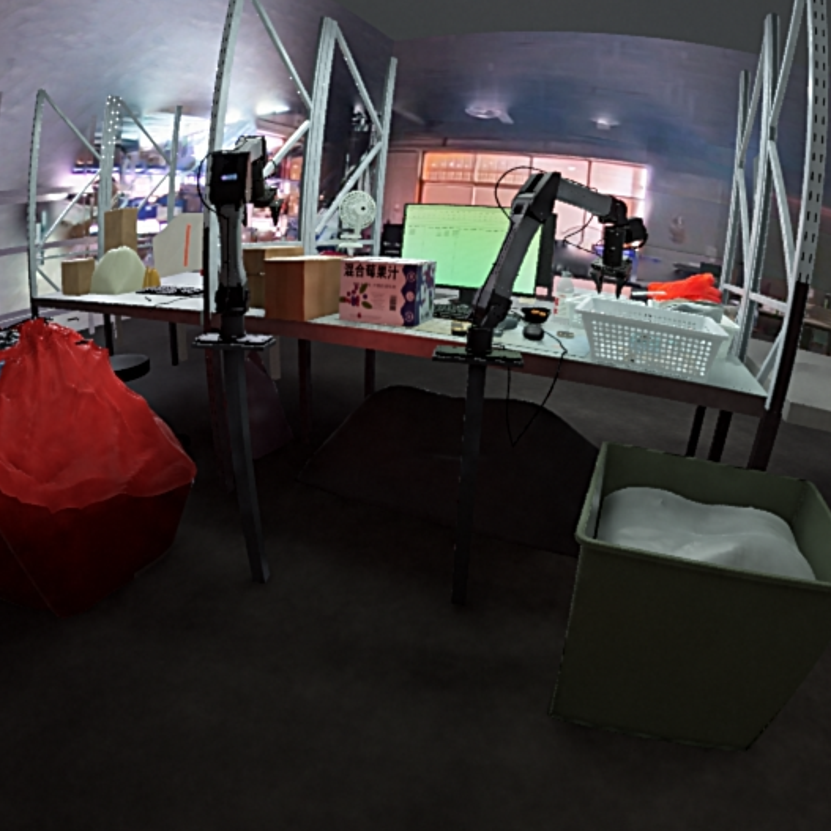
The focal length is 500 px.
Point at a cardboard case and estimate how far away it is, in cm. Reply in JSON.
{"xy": [361, 284], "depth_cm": 142.1}
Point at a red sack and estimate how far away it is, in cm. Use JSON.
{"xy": [62, 549], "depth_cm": 92.7}
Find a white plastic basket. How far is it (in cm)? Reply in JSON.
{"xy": [711, 335], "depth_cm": 109.5}
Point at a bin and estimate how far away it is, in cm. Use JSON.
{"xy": [705, 683], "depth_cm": 87.5}
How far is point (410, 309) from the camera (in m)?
1.418
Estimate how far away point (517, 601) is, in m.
1.443
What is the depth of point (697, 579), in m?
0.794
